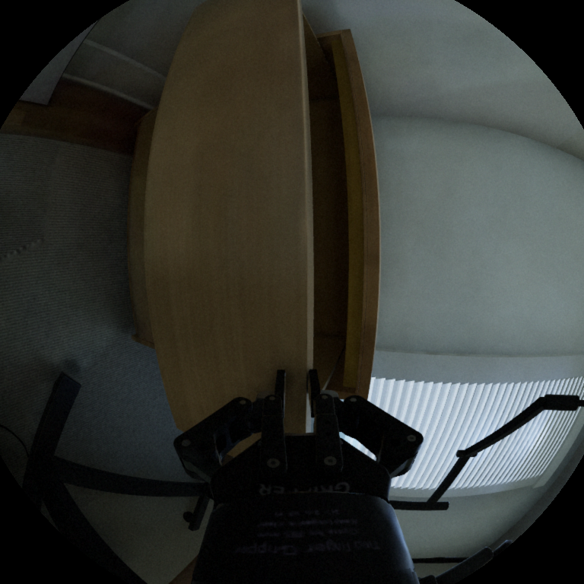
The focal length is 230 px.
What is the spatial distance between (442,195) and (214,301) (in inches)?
35.68

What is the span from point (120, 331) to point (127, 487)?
61.1 cm

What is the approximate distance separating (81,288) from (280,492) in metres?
0.799

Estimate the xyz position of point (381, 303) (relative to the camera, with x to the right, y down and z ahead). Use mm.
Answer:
(350, 43, 855)

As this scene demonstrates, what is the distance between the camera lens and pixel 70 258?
0.466 meters

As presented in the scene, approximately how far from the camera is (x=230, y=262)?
0.614ft

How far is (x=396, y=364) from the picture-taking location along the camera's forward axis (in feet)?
2.721

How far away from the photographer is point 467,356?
2.325ft

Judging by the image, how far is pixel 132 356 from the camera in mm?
704

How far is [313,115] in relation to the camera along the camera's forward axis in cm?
53.9

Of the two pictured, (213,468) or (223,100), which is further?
(223,100)

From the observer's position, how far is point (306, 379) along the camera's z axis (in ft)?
0.580

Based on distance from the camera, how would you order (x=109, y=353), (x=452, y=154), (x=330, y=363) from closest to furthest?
(x=330, y=363) → (x=109, y=353) → (x=452, y=154)

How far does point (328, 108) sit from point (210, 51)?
18.68 inches

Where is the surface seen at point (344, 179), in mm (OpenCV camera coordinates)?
(139, -297, 545)

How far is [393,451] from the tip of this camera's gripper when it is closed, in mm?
108

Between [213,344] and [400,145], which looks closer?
[213,344]

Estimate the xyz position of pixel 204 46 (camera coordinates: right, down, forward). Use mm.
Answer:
(-116, -329, 163)

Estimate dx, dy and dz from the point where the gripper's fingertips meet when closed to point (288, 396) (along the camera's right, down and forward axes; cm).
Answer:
(-0.7, 1.5, 0.1)

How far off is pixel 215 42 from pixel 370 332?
0.494m

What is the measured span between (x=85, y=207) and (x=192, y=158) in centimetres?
64.6

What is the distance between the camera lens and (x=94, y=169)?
47.8 cm

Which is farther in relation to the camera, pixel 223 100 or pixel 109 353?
pixel 109 353

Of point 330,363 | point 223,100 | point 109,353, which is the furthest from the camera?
point 109,353

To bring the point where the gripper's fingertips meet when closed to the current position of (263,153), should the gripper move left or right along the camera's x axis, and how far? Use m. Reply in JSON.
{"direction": "left", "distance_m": 0.027}

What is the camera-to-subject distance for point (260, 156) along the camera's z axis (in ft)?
0.531

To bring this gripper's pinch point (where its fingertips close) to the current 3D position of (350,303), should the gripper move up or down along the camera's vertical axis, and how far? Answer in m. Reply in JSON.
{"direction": "up", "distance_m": 0.056}
